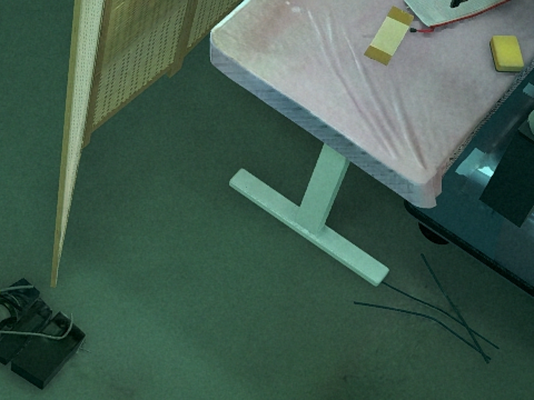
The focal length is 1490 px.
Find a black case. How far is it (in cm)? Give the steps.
Pixel: (57, 352)
Edge pixels: (33, 338), (63, 365)
Apparent size = sqrt((63 - 33)**2 + (365 - 338)**2) = 40 px
True size ~ 11.2 cm
Distance from the camera = focal length * true size / apparent size = 1490 * 11.2 / 40 = 417.2 cm
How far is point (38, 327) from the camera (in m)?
4.209
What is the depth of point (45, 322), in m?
4.240
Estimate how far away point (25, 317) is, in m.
4.213
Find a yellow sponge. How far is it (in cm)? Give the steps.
Pixel: (504, 56)
Edge pixels: (493, 57), (520, 51)
Apparent size = sqrt((520 - 493)**2 + (57 - 51)**2) = 28 px
True size ~ 8.0 cm
Distance from the camera = focal length * true size / apparent size = 1490 * 8.0 / 28 = 425.7 cm
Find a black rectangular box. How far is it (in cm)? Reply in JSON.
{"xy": [42, 311], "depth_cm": 423.2}
